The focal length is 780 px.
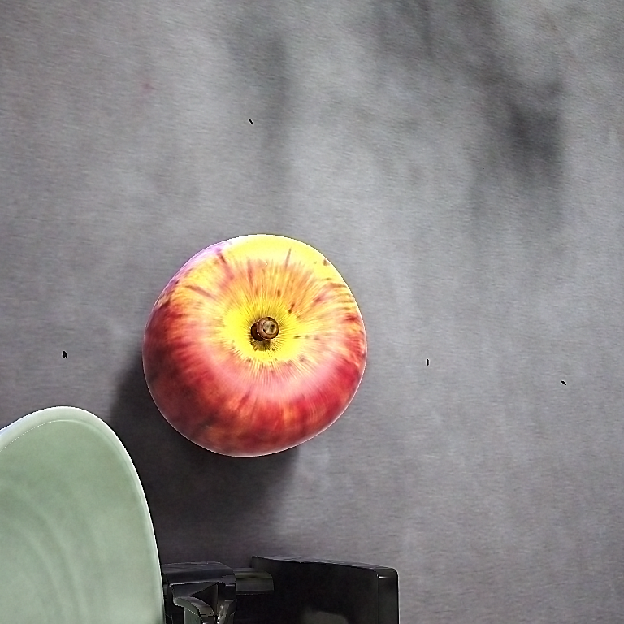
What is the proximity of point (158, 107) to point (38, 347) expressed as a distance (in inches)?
4.09

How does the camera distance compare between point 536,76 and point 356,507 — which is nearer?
point 356,507

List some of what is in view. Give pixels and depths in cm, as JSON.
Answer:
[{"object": "red apple", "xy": [230, 319], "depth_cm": 23.0}]

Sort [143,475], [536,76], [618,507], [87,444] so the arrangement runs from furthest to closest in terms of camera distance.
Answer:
[536,76], [618,507], [143,475], [87,444]

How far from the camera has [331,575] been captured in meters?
0.228

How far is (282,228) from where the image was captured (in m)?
0.312

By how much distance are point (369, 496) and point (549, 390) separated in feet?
0.336

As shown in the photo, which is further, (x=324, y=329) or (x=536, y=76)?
(x=536, y=76)

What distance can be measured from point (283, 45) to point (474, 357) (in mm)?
155

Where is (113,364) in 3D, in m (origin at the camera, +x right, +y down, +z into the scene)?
(-0.069, 0.018, 0.273)

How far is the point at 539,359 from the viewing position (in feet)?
1.147

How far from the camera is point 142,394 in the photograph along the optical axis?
0.275 m

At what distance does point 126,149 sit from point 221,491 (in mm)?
131

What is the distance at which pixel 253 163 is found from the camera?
0.313 metres

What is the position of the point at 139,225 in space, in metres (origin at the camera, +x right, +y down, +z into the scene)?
(-0.064, -0.032, 0.288)

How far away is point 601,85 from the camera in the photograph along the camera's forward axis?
40.6cm

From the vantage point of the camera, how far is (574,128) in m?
0.391

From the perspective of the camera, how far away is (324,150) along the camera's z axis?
0.328 meters
